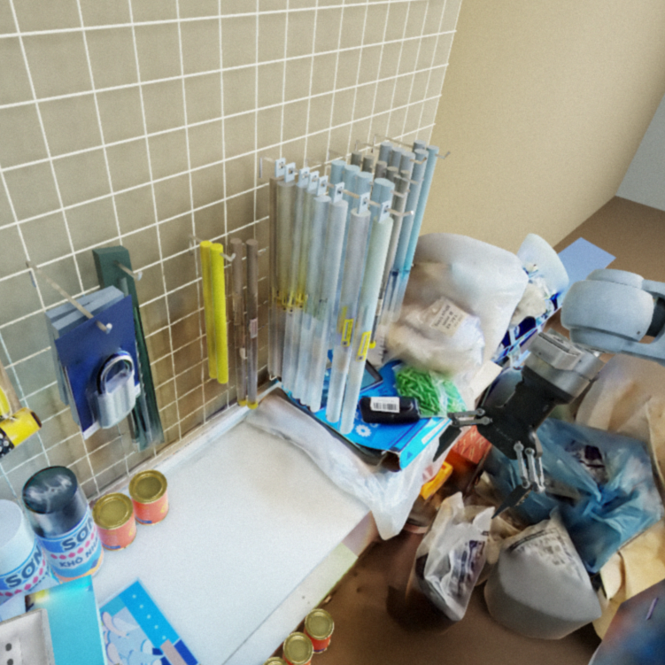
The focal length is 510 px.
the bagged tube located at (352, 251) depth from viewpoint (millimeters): 631
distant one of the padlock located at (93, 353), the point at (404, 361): point at (404, 361)
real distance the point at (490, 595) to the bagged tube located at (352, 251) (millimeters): 810
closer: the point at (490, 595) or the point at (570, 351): point at (570, 351)
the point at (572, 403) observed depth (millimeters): 1293
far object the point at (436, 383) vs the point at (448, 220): point at (448, 220)
